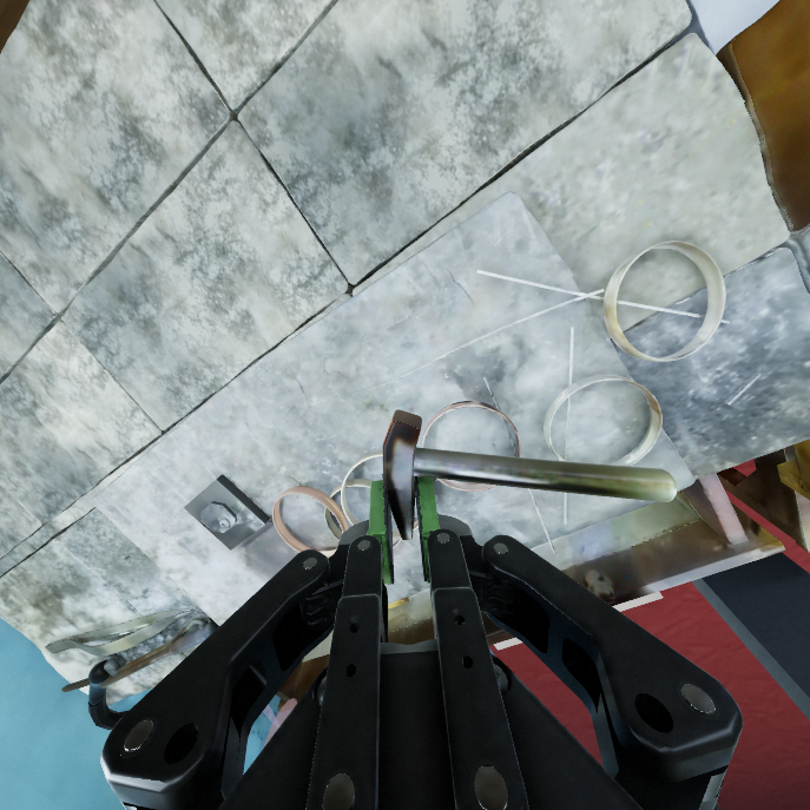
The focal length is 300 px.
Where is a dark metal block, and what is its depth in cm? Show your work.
Pixel: (237, 517)
Edge pixels: (202, 490), (251, 535)
Size in pixels = sqrt((251 - 202)^2 + (535 - 490)^2) = 67 px
Physical size ≈ 5.1 cm
Depth = focal length * physical size / size in pixels = 300 * 5.1 / 67 = 22.8 cm
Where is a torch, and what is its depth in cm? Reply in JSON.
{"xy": [101, 680], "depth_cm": 34.0}
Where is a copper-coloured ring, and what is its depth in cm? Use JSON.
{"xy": [291, 542], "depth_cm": 23.9}
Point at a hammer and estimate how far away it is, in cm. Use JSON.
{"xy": [400, 495], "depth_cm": 14.1}
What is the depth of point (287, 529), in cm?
24.2
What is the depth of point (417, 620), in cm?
50.2
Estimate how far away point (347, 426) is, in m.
0.209
